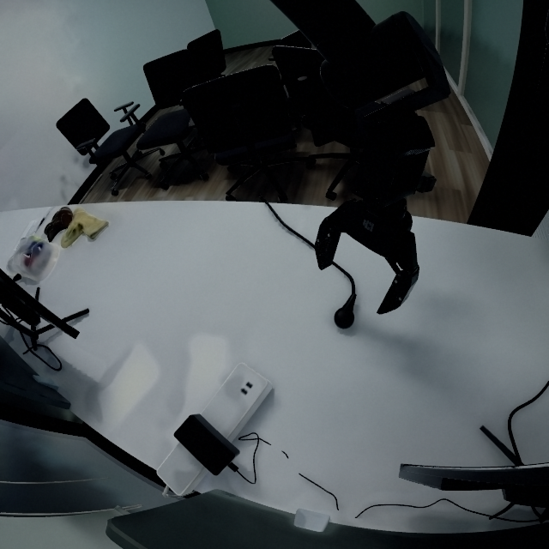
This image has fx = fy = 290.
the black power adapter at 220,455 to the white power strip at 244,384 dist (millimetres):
119
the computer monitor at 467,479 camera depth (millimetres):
102
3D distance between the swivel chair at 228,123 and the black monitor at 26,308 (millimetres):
1189
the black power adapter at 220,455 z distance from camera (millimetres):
328
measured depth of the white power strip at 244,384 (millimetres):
414
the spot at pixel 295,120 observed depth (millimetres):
1523
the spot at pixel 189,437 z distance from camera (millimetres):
342
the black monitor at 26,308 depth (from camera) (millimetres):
434
